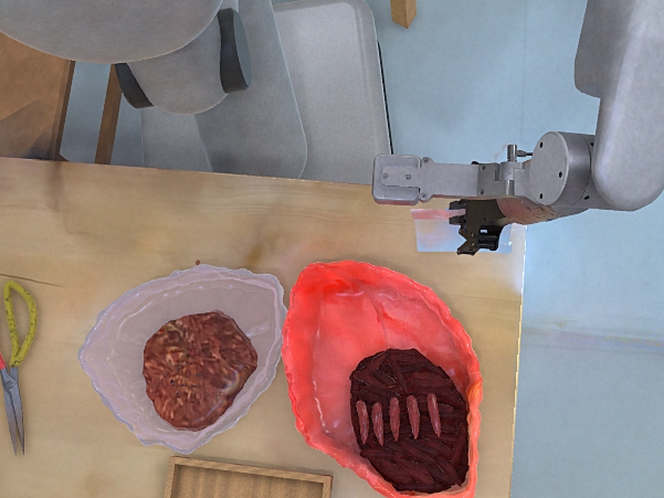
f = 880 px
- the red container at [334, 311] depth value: 111.4 cm
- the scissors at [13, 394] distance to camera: 113.3 cm
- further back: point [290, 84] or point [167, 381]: point [290, 84]
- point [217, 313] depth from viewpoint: 111.6 cm
